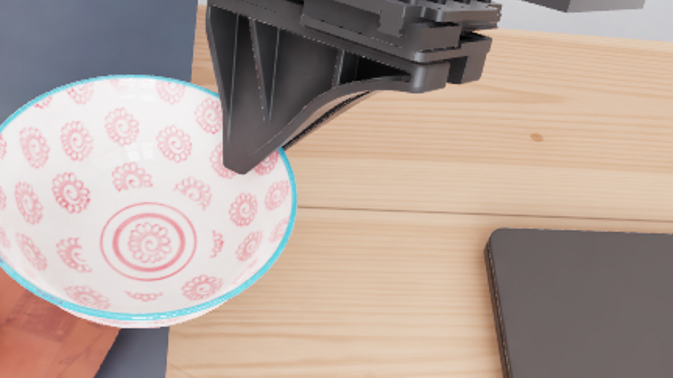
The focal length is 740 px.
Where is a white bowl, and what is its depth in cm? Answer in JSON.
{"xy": [133, 220], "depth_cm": 33.5}
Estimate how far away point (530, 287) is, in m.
0.39
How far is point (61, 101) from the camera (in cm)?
30.7
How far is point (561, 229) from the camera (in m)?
0.44
